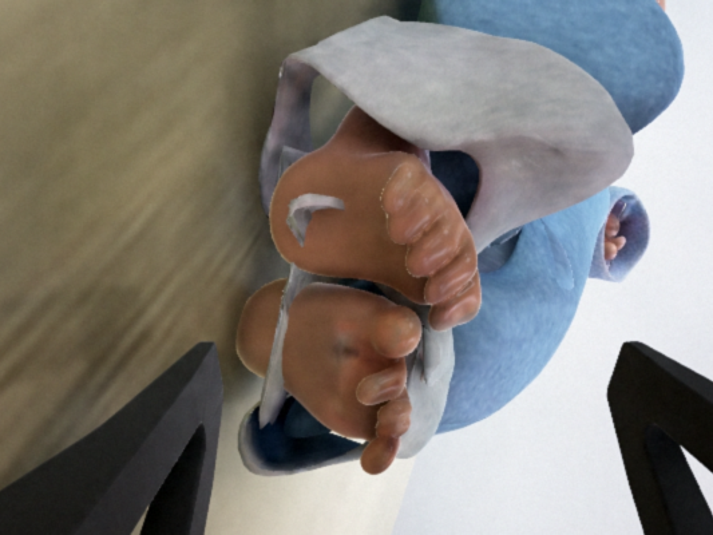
[request] What distance separates the baby doll seen at [474, 131] from the camera?
A: 20.1 cm
B: 36.8 cm
C: 11.0 cm
[reply] C: 11.0 cm
[request] What distance separates the spot at pixel [620, 372] from the camera?
A: 11.2 cm
B: 46.8 cm
C: 29.0 cm
D: 18.0 cm
[reply] A: 11.2 cm
[request] What distance separates the spot at pixel [147, 467] from the camera?
A: 5.0 cm
B: 7.6 cm
[reply] B: 7.6 cm
[request] What distance separates the spot at pixel [379, 159] from the camera?
A: 11.6 cm
B: 5.8 cm
[reply] A: 11.6 cm
[request] What distance separates the spot at pixel [498, 154] from the camera?
A: 11.6 cm
B: 3.7 cm
C: 6.6 cm
D: 20.6 cm
[reply] A: 11.6 cm
[request] What distance separates the spot at pixel [232, 511] from the camera?
A: 18.3 cm
B: 9.8 cm
[reply] A: 18.3 cm
[request] How far does the spot at pixel [649, 75] lie from the point of view of this shot?
A: 5.0 cm
B: 14.1 cm
C: 23.8 cm
D: 8.4 cm
[reply] B: 14.1 cm
[request] how far away is the spot at pixel [256, 131] from the camera in this shot
A: 35.7 cm
B: 22.2 cm
C: 13.8 cm
D: 57.4 cm
[reply] C: 13.8 cm
